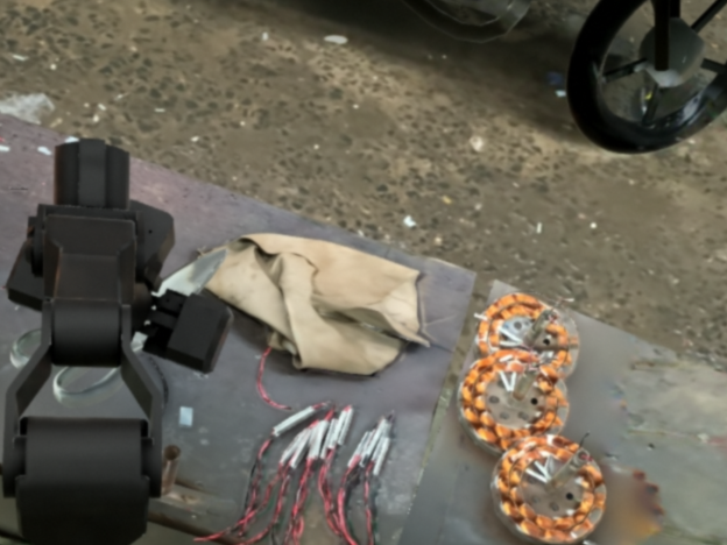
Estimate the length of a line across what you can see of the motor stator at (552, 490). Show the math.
True size: about 12.3 cm
Edge pixels: (494, 505), (603, 478)
Apparent size = sqrt((603 - 494)^2 + (505 - 478)^2) = 112 px
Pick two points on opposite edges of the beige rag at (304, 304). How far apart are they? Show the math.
True size: about 23.4 cm
Edge pixels: (206, 290), (418, 322)
Apparent size = sqrt((418 - 206)^2 + (322 - 290)^2) = 214 px
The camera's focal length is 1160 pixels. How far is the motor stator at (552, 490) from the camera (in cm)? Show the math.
Distance = focal length * true size / apparent size = 1160 * 12.3 / 112 = 127.4 cm
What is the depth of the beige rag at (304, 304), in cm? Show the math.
Distance = focal length * true size / apparent size = 1160 * 23.4 / 214 = 126.8 cm
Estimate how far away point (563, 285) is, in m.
2.78
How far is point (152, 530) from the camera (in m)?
1.37
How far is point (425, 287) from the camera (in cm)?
134.8
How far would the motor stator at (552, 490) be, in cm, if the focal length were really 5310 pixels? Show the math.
Distance = focal length * true size / apparent size = 5310 * 12.3 / 112 = 583.2 cm
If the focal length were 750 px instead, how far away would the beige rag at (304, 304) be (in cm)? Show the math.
Distance = focal length * true size / apparent size = 750 * 23.4 / 214 = 82.0 cm
